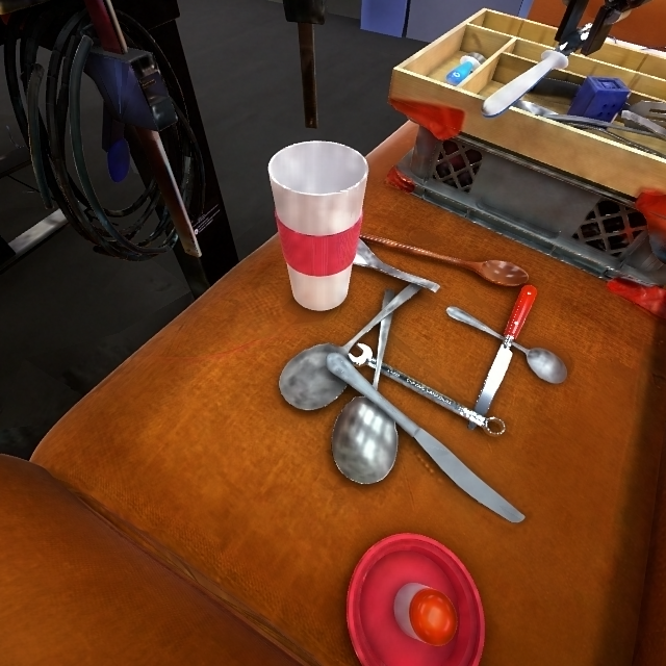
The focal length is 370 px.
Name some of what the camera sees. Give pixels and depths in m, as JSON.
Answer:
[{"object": "black cables", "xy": [60, 47], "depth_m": 0.226}, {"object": "butter knife", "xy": [508, 512], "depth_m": 0.321}, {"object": "white handled utensil", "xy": [563, 49], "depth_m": 0.367}]

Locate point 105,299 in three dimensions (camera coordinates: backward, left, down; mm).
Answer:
(-1033, 632, -94)

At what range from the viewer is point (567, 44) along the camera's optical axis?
36.6 cm

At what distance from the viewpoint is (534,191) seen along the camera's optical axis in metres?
0.487

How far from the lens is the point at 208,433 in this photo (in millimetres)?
349

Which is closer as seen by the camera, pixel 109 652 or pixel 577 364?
pixel 109 652

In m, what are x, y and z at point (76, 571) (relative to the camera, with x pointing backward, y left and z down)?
(-0.251, 0.174, 0.162)

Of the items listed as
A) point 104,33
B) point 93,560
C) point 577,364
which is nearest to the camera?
point 104,33

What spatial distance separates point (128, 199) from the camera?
1306 mm

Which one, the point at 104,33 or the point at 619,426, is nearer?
the point at 104,33

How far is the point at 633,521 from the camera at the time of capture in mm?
332

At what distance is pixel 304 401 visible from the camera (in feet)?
1.183

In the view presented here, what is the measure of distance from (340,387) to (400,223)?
0.932 ft

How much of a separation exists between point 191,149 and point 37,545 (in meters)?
0.346

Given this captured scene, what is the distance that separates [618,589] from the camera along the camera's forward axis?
30.1 centimetres

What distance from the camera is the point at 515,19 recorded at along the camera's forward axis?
1.948 ft

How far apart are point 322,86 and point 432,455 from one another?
2.049 m

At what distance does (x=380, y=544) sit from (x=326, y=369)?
0.169 m
